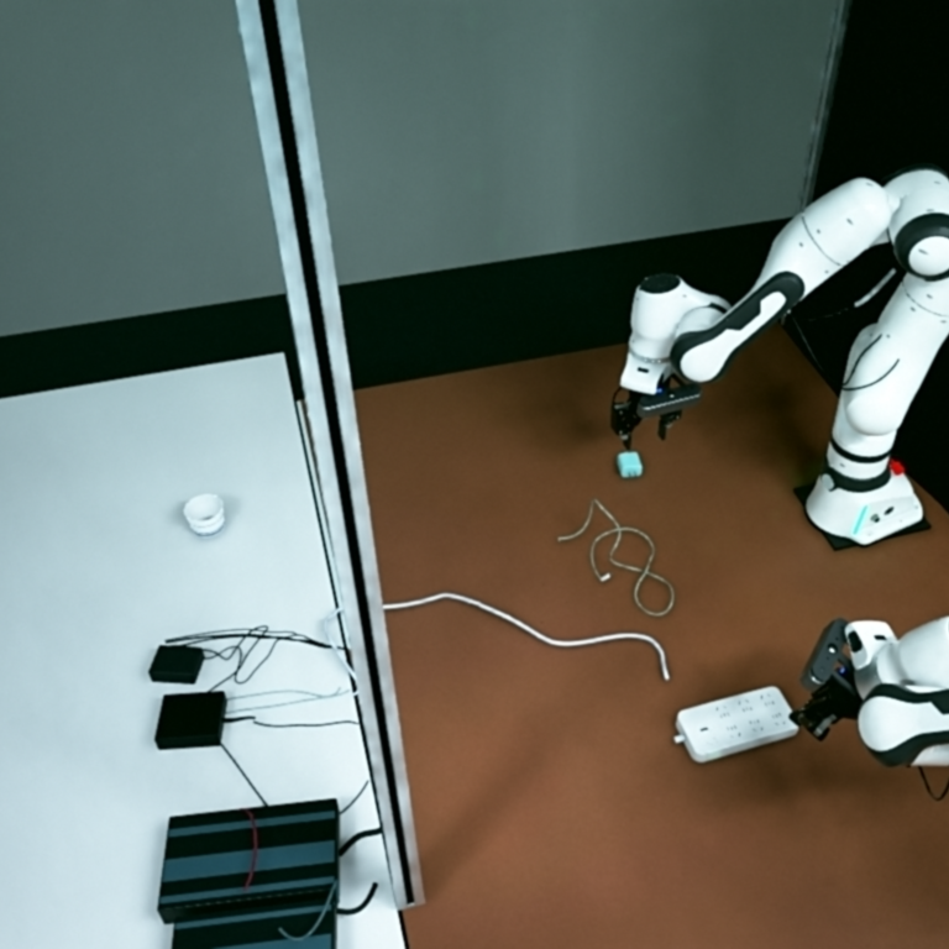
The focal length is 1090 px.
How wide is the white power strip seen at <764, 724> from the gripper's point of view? 0.09m
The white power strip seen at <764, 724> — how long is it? 0.20m
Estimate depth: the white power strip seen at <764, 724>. 1.77m
